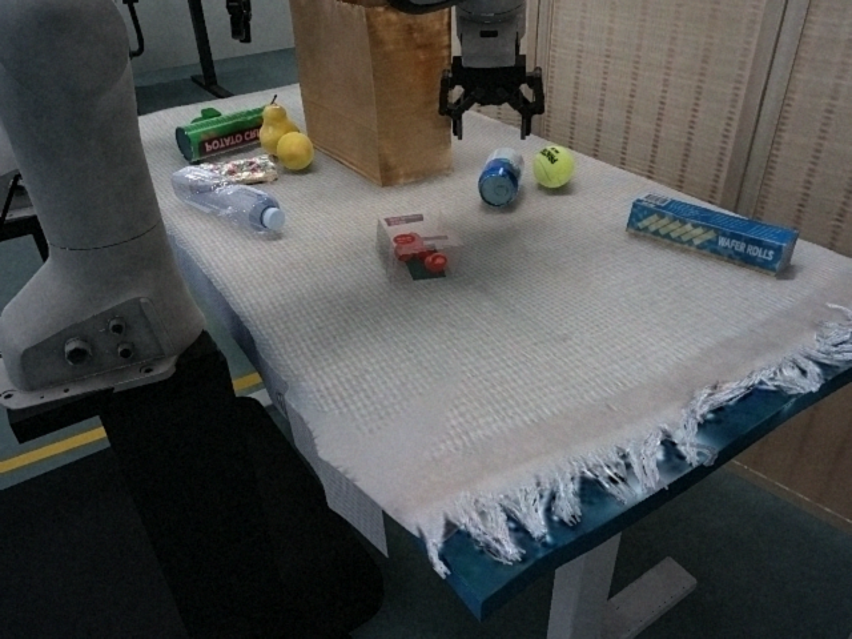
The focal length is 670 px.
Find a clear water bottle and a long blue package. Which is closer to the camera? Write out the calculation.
Clear water bottle: pixel (214, 189), depth ~ 101.5 cm
Long blue package: pixel (678, 228), depth ~ 91.8 cm
Depths: 91.8 < 101.5
Closer to the camera: long blue package
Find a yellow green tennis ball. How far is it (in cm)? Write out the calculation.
Pixel: (550, 167)
Edge pixels: (532, 167), (573, 167)
Size in the image = 573 - 532 = 41 px
Physical size ~ 6.6 cm
Distance = focal length * physical size / size in the image = 670 * 6.6 / 41 = 107.9 cm
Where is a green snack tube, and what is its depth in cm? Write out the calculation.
Pixel: (200, 137)
Edge pixels: (222, 116), (230, 150)
Size in the image = sqrt((230 - 222)**2 + (150 - 116)**2) = 35 px
Physical size ~ 6.4 cm
Distance = focal length * physical size / size in the image = 670 * 6.4 / 35 = 122.5 cm
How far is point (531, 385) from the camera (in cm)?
69.6
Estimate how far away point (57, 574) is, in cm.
118.5
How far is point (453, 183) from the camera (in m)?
1.148
